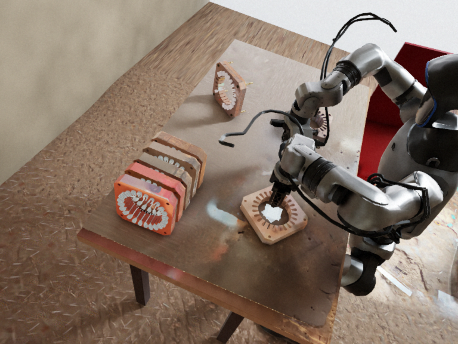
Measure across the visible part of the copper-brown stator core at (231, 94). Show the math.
Actual size ≈ 13.5 cm
Opposite edges: (228, 114), (235, 70)
Size in pixels = √((235 - 228)² + (114 - 70)²) = 45 px
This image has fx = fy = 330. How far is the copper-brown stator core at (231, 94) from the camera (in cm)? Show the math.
Distance = focal length × actual size / size in pixels = 330 × 13.5 / 45 = 99.0 cm
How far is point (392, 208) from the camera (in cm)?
50.8
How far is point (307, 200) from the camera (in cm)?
55.7
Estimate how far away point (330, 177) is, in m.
0.524
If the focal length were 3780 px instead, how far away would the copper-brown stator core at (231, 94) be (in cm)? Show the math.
Distance = focal length × actual size / size in pixels = 3780 × 13.5 / 45 = 1134.0 cm
